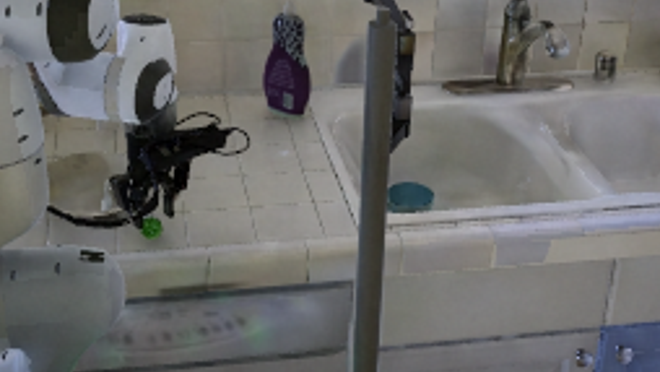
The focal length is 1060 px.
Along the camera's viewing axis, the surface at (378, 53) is 1.08 meters out.
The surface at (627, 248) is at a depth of 1.80 meters.
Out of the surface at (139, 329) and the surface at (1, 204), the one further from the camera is the surface at (139, 329).
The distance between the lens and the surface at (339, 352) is 1.80 meters.
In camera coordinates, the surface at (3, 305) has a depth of 1.14 meters.
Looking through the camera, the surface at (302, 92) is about 2.05 meters away.
